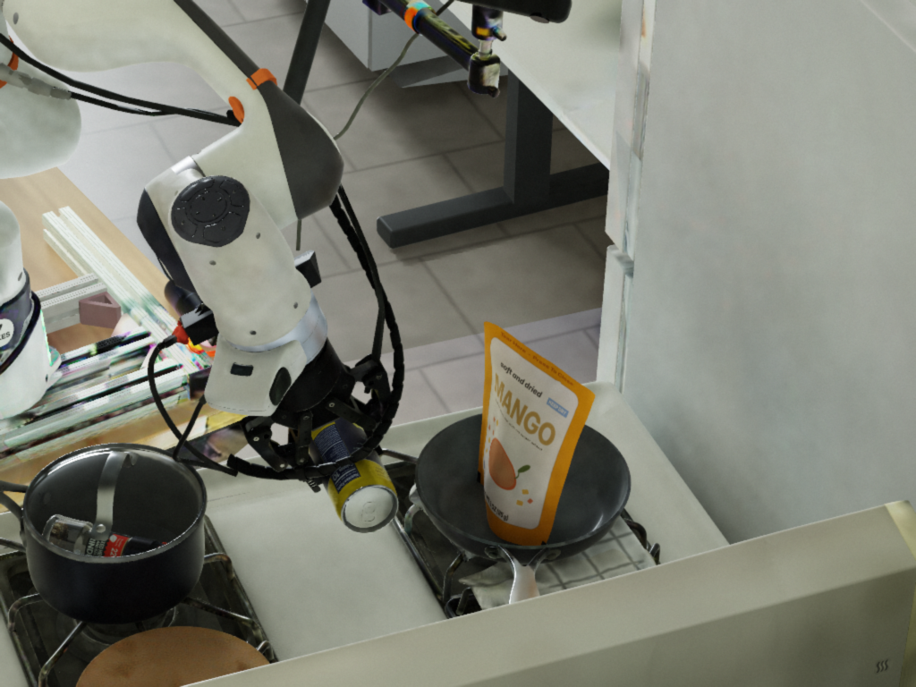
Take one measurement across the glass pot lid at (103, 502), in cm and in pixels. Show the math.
Actual span ≈ 16.8 cm
Edges: (23, 502), (207, 502)
Span in pixels = 207 - 23 = 184 px
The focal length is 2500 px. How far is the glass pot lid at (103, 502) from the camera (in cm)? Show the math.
Depth = focal length * actual span / span in pixels = 2500 * 16.8 / 184 = 228.3 cm
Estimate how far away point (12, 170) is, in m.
2.610
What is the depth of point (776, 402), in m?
2.345
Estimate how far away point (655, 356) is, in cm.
259.7
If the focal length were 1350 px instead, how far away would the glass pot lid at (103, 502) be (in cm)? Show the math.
Depth = focal length * actual span / span in pixels = 1350 * 16.8 / 184 = 123.3 cm
